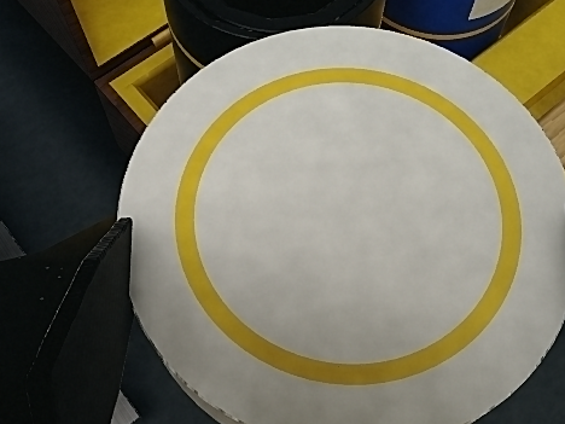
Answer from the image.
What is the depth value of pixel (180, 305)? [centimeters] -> I'd estimate 11.0 cm.
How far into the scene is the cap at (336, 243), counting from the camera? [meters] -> That's 0.114 m.
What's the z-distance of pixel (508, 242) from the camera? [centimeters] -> Maybe 11.4 cm.
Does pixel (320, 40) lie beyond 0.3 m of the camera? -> no
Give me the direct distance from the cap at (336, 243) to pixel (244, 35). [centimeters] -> Straight line: 9.0 cm.
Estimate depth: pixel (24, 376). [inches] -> I'd estimate 2.8 in.
